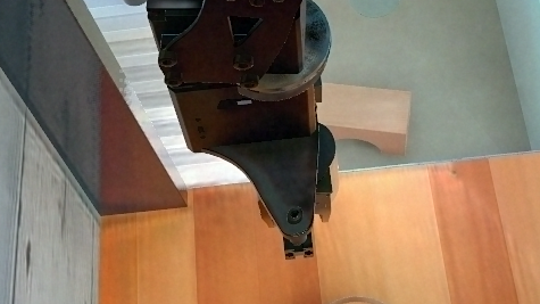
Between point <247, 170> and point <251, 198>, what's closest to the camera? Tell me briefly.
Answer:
That would be point <247, 170>.
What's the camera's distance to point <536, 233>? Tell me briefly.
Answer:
Point <536, 233> sits about 45 centimetres away.
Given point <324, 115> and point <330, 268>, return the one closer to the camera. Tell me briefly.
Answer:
Point <330, 268> is closer.
